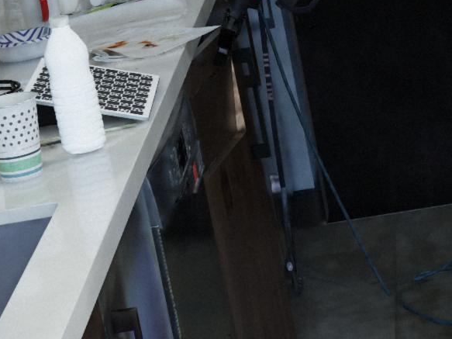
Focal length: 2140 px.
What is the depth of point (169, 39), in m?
3.853
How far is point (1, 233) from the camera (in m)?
2.914
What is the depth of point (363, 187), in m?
5.907
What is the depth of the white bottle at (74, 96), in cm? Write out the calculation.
Real size ≈ 18.8 cm
Edge pixels: (60, 27), (86, 153)
Size in the image = sqrt((86 - 60)^2 + (153 - 27)^2) = 129 px
Depth = focal length * real size / size in the image = 2140 * 18.8 / 129 = 311.9 cm
